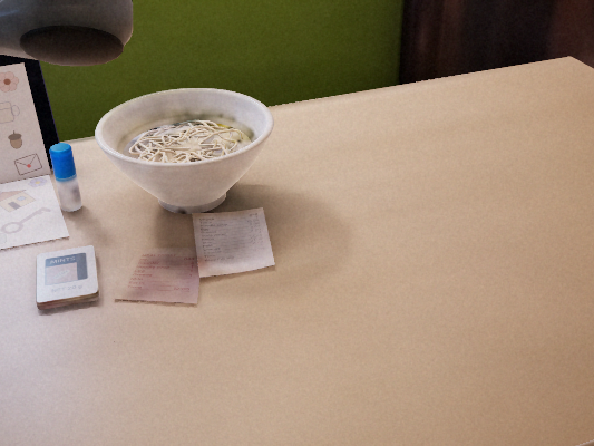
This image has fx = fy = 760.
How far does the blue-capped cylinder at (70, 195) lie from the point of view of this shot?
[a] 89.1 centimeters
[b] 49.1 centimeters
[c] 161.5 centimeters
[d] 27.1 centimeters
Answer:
a
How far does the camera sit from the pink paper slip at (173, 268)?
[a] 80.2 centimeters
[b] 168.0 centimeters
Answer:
a
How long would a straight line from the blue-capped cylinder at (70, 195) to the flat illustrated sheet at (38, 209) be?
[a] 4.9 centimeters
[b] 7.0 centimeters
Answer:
a
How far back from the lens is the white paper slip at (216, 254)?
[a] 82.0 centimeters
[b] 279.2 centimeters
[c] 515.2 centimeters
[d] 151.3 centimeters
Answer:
a
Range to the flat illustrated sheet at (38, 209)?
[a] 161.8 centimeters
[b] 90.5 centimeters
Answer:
b
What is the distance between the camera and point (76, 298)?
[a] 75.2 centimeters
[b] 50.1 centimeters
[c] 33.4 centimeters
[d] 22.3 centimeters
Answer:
a
